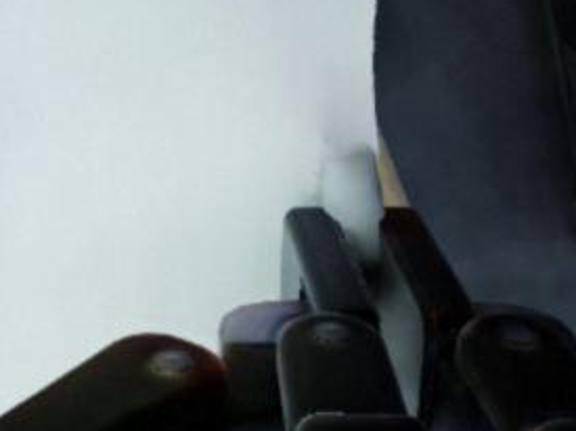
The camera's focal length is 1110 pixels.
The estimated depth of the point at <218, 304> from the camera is 18.3 centimetres.
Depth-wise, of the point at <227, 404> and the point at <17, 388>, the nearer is the point at <227, 404>.
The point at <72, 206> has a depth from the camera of 19.6 centimetres.
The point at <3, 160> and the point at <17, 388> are 4.9 centimetres apart.
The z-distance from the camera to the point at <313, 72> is 17.0 centimetres.
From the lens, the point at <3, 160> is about 20.0 centimetres away.
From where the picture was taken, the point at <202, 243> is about 18.4 centimetres away.
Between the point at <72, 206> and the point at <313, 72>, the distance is 5.4 centimetres.
